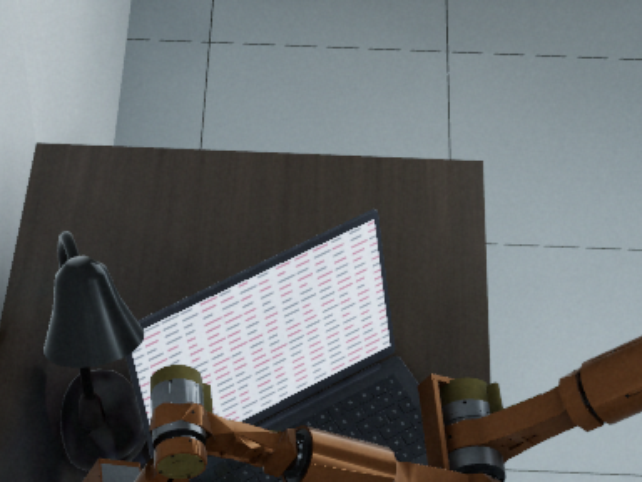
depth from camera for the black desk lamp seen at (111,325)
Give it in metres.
1.69 meters
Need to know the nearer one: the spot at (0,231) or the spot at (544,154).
The spot at (0,231)
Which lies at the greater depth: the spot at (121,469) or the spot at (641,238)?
The spot at (641,238)
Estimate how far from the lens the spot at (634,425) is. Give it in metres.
3.00 meters
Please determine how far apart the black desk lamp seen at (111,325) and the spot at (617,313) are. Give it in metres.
1.60 meters
